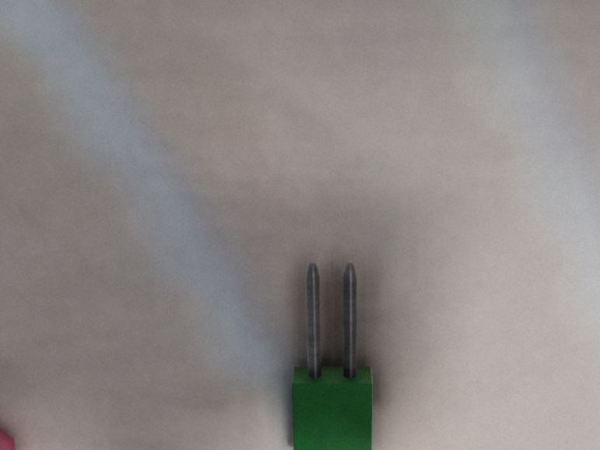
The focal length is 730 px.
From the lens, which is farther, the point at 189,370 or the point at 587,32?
the point at 189,370

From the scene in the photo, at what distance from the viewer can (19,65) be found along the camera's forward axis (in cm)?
15.0

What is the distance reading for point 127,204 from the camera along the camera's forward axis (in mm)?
158

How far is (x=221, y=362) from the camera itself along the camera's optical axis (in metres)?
0.170

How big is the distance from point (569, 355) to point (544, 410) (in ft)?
0.051

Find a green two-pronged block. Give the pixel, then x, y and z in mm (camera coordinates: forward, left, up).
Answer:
(316, 397), at (161, -4, -38)

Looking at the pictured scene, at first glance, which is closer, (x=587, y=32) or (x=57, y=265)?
(x=587, y=32)

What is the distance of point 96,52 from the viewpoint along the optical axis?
0.488 feet

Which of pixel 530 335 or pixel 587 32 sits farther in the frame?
pixel 530 335

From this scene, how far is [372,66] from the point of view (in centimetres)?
14.7

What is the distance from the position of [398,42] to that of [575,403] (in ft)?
0.311

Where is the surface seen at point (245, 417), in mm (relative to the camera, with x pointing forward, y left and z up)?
(174, 13, -46)

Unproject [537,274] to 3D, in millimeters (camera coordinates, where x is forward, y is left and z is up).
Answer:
(160, -53, -11)

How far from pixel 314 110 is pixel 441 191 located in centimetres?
3.2

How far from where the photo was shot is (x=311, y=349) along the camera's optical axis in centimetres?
16.0

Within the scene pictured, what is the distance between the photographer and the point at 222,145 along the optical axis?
0.504 ft

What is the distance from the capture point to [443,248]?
0.159m
